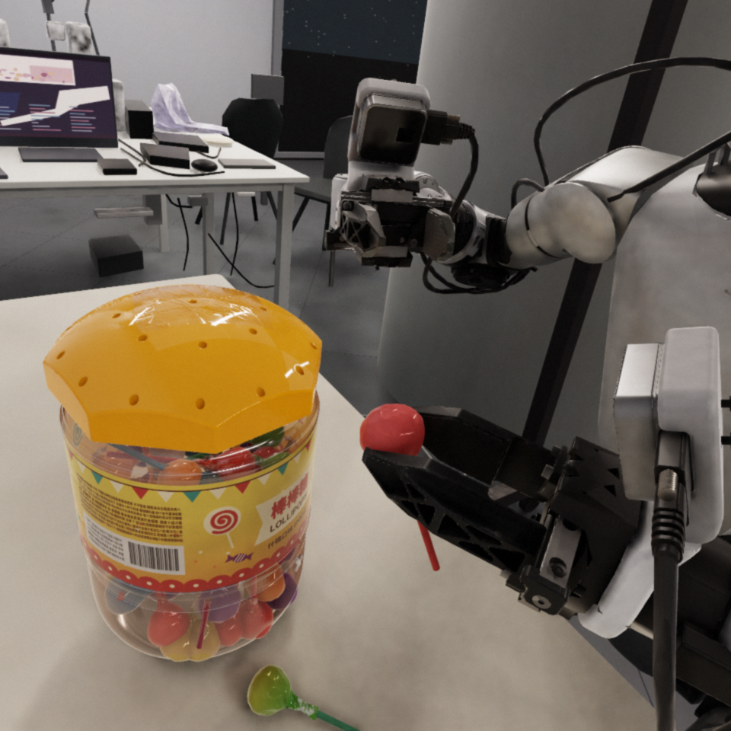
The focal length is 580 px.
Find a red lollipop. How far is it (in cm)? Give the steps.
Location: (379, 425)
Endpoints: (361, 425), (424, 431)
Size in the image = sqrt((424 - 361)**2 + (431 - 425)**2) = 63 px
True size ~ 2.8 cm
Depth = focal length * true size / size in the image = 580 * 2.8 / 63 = 25.8 cm
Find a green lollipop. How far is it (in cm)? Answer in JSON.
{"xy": [274, 681], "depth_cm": 33.8}
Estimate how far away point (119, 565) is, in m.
0.321
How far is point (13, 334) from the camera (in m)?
0.705
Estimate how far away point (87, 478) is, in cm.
30.0
